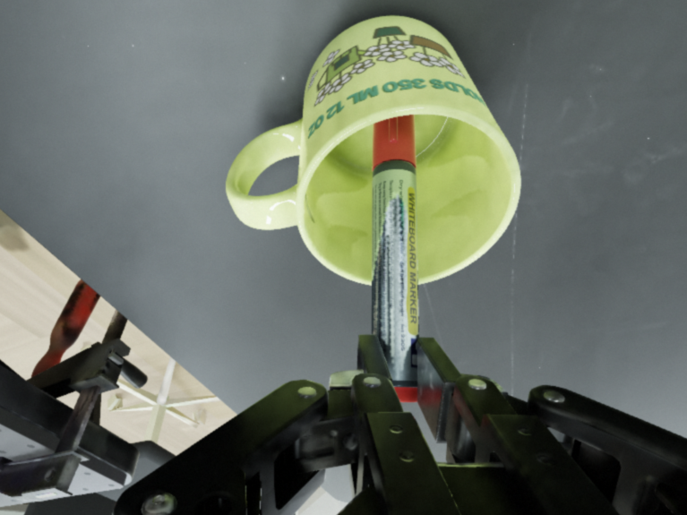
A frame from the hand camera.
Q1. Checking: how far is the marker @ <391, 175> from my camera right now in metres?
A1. 0.175 m

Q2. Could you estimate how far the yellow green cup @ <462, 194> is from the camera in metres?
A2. 0.216 m

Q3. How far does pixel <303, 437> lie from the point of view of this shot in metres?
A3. 0.107 m

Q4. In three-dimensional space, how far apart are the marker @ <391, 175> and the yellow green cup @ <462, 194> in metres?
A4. 0.056 m

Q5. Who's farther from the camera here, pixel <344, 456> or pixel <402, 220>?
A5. pixel <402, 220>

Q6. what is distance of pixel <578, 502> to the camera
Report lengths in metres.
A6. 0.071 m

